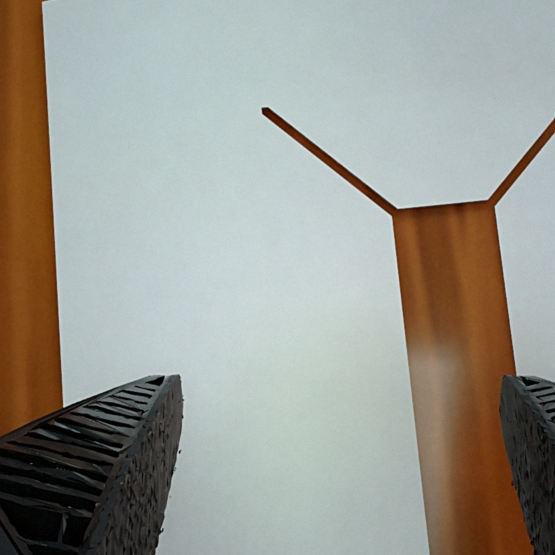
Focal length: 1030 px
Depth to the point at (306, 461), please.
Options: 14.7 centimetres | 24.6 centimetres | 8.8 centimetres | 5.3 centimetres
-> 24.6 centimetres
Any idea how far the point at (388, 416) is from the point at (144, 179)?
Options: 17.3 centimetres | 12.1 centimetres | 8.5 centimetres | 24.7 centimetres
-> 8.5 centimetres
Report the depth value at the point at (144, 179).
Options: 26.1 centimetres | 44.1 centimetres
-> 26.1 centimetres
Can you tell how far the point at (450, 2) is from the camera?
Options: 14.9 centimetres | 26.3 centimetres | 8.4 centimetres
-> 26.3 centimetres
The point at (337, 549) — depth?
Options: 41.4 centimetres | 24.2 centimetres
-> 24.2 centimetres
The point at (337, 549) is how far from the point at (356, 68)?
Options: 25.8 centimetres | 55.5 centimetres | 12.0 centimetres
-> 12.0 centimetres
